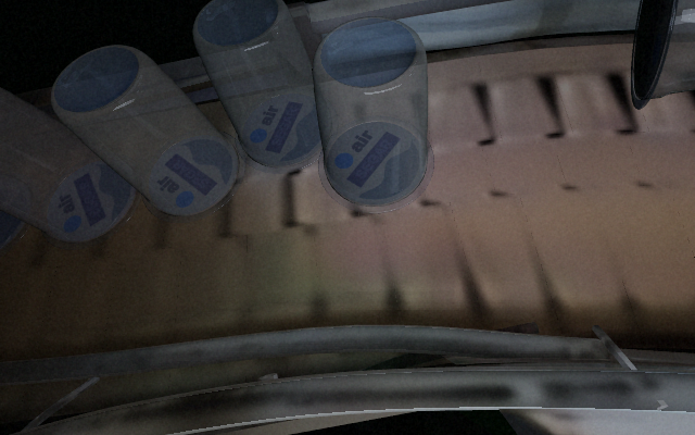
Compute the depth of pixel (36, 92) in camera coordinates.
=> 25 centimetres.
I'd like the distance from the camera to the clear water cup located at (364, 153).
=> 16 centimetres.
Note to self: check how much farther pixel (37, 91) is from the camera than pixel (353, 5).
=> 5 centimetres.
